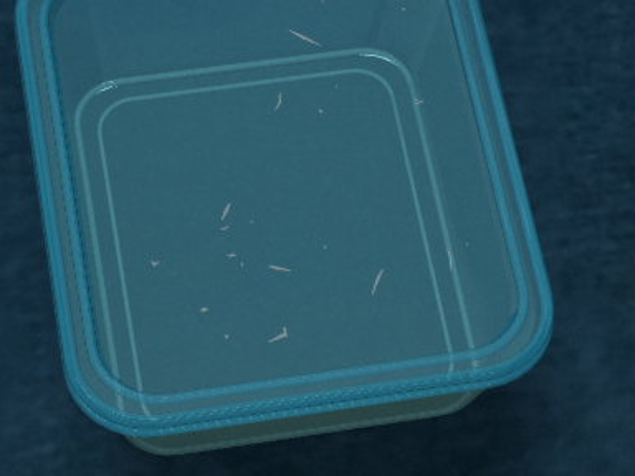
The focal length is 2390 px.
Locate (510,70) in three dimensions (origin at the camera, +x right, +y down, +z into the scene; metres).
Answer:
(0.057, -0.049, 0.700)

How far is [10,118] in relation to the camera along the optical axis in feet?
2.248

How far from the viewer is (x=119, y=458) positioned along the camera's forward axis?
63.7 centimetres

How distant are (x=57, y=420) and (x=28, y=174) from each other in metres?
0.077

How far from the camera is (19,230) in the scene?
0.668m

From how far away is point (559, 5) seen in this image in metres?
0.712

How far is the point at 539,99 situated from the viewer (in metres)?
0.696

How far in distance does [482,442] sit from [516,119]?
10.3cm

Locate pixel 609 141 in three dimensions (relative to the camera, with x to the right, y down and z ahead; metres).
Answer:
(0.085, -0.028, 0.690)

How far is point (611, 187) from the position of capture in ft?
2.241

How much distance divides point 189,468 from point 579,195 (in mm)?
139

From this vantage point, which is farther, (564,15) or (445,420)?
(564,15)

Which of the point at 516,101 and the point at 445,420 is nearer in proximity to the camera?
the point at 445,420

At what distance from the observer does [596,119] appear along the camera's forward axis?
694 millimetres

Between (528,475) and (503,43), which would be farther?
(503,43)

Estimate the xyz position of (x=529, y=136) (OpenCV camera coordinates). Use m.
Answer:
(0.061, -0.029, 0.690)

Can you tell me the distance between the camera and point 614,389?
65.3 centimetres

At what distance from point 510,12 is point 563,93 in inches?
1.24

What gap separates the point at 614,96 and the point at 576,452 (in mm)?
114

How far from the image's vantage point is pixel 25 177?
0.676 m
